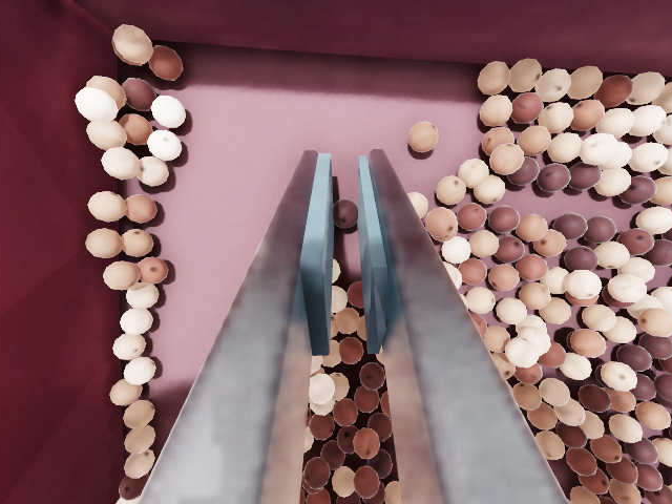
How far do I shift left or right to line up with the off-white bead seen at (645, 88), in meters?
About 0.078 meters right, I think.
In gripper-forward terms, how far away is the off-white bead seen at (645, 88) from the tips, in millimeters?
Estimated 13 millimeters.
